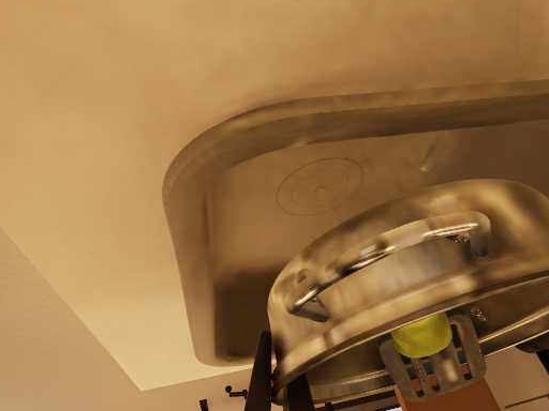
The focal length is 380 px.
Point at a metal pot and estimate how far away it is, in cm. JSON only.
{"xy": [502, 233], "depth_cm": 8.0}
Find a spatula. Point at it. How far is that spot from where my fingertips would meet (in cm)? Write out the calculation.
Where the fingertips would meet: pixel (278, 341), depth ≈ 11.2 cm
Spatula: pixel (448, 379), depth ≈ 14.5 cm
Ahead = object depth - fingertip depth = 14.5 - 11.2 = 3.3 cm
Right of the fingertips ≈ 6.5 cm
Down from the fingertips ≈ 2.6 cm
Distance = √(ahead² + right² + down²) = √(3.3² + 6.5² + 2.6²) = 7.7 cm
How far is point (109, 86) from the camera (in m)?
0.086
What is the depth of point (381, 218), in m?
0.087
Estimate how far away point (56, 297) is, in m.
1.525
